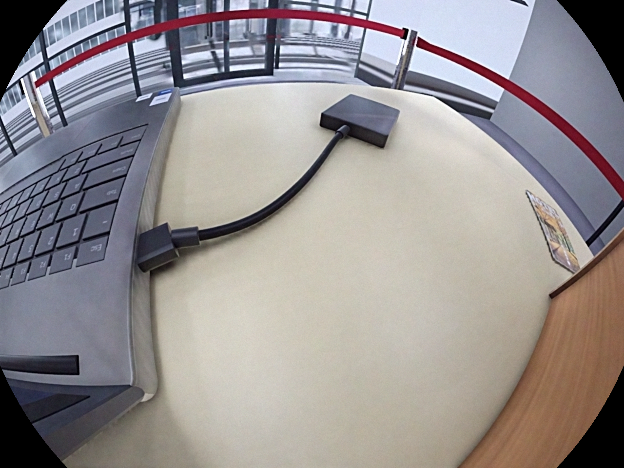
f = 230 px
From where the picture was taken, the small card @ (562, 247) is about 11.0 centimeters away.
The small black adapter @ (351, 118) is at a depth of 14.3 centimeters.
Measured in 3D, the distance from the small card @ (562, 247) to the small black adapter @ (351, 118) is 20.0 centimeters.
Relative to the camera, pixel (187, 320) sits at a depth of 6.4 centimeters.
